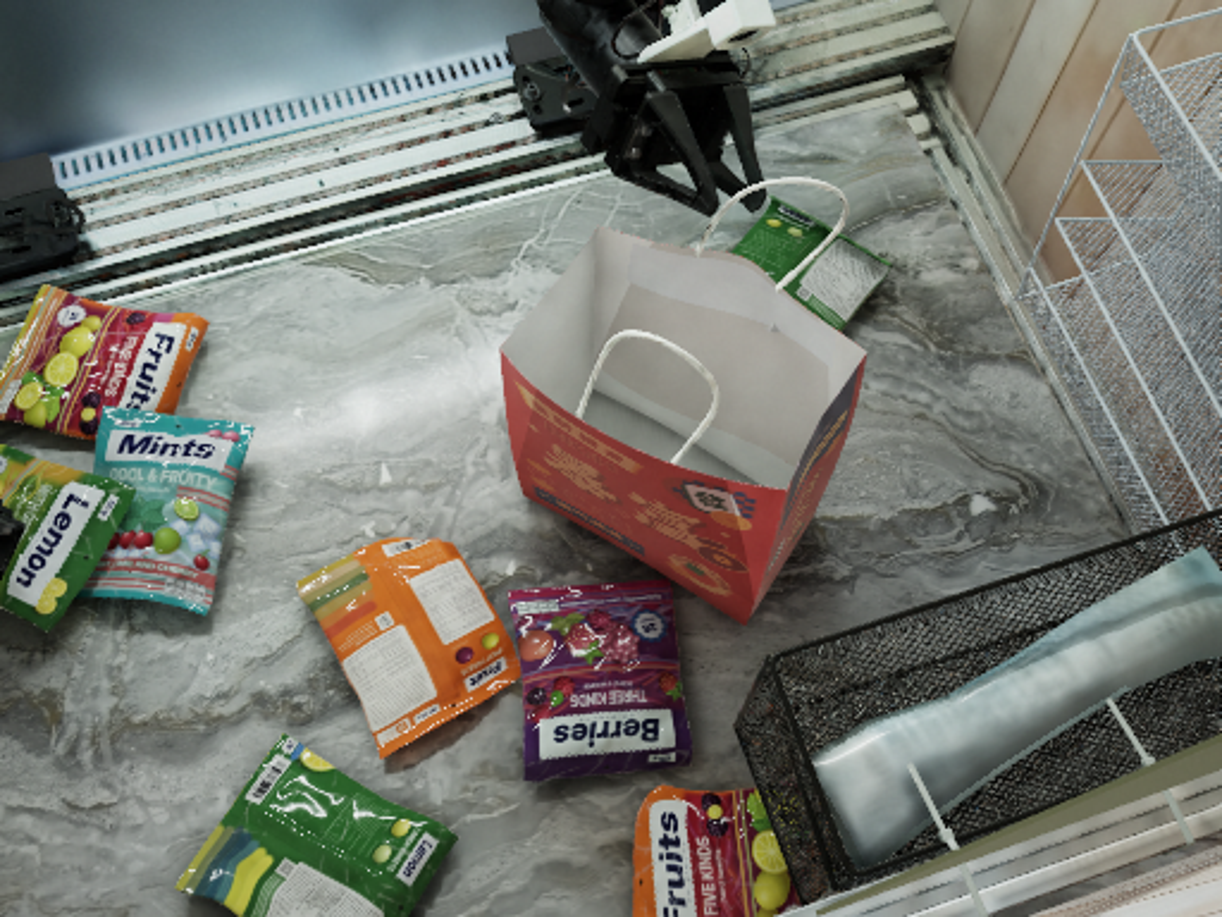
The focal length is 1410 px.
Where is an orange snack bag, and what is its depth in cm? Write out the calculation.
Position in the image: (423, 638)
Endpoints: (368, 544), (453, 716)
Span in the image = sqrt((453 - 368)^2 + (716 - 544)^2) = 192 px
Physical span ≈ 15.0 cm
Distance = focal length * physical span / span in the image = 1410 * 15.0 / 192 = 110.2 cm
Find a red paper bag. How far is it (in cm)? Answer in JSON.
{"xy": [667, 380], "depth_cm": 106.5}
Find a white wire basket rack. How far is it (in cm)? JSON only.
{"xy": [1187, 127], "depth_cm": 78.1}
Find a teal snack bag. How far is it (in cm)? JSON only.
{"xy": [189, 519], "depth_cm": 108.3}
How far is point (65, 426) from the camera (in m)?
1.13
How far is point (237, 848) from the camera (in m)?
0.99
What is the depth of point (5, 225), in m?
1.19
